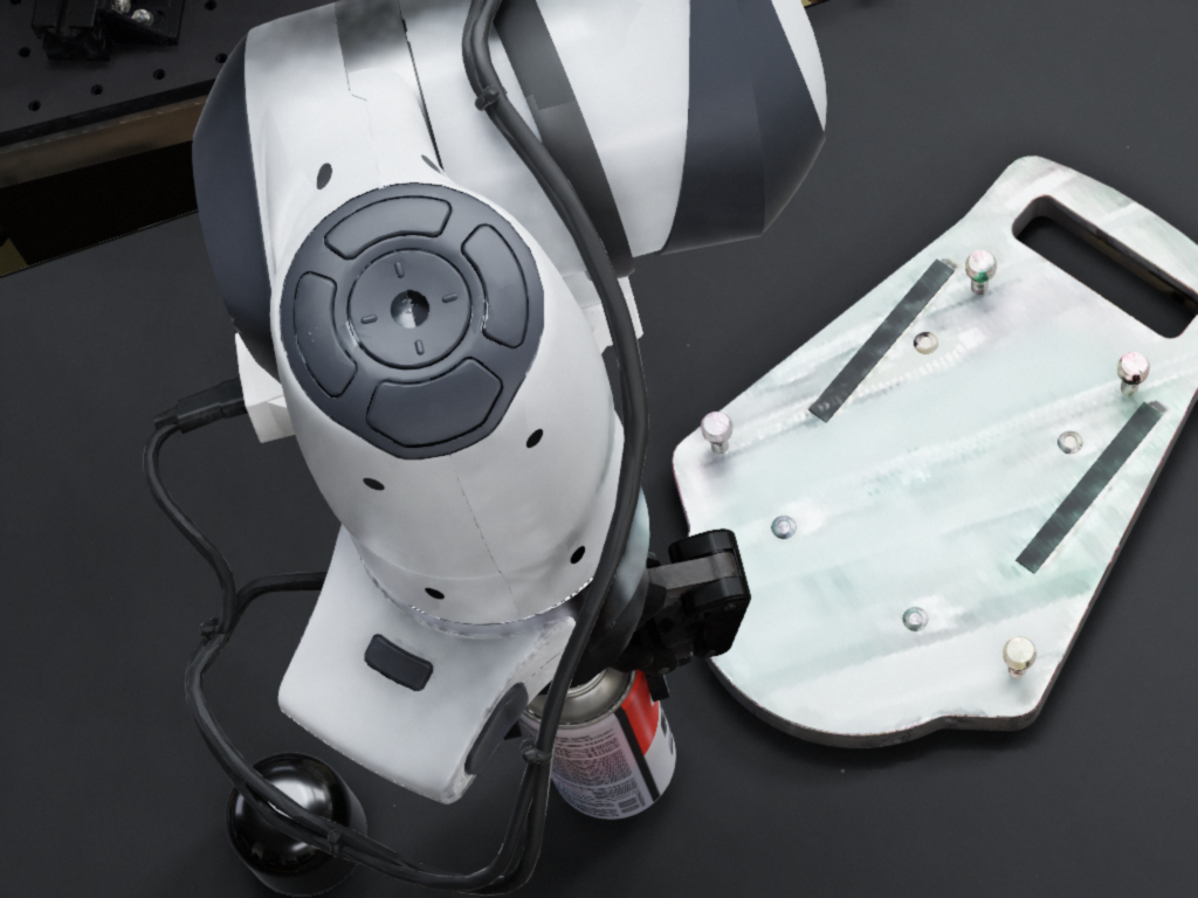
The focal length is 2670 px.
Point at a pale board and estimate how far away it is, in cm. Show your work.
Position in the image: (995, 508)
Opposite edges: (781, 730), (1066, 166)
Apparent size = √((1066 - 781)² + (730 - 166)²) = 632 px
Real size ≈ 28.6 cm
Distance from the camera = focal length · real size / apparent size = 2670 · 28.6 / 632 = 120.8 cm
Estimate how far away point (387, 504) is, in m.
0.701
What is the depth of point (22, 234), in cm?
178.2
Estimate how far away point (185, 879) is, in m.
1.119
